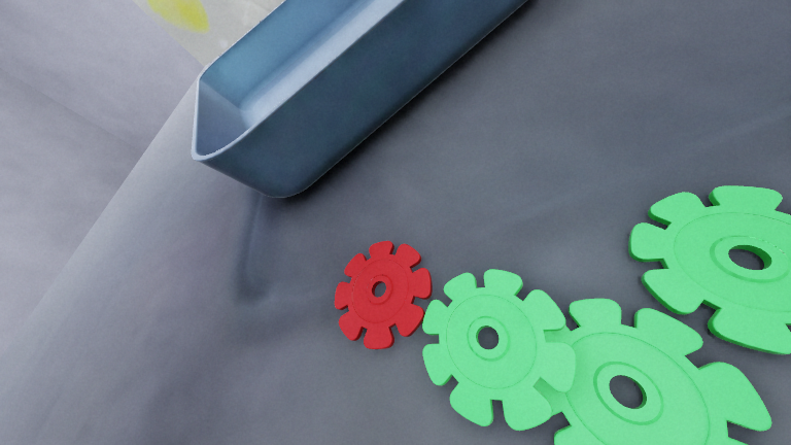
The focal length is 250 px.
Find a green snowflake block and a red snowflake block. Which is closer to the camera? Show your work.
Green snowflake block: at (526, 356), depth: about 5.1 cm
Red snowflake block: at (360, 302), depth: about 7.6 cm
Depths: 5.1 < 7.6
Answer: green snowflake block
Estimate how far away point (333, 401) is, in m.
0.07
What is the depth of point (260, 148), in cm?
9.0
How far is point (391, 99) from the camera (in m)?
0.11
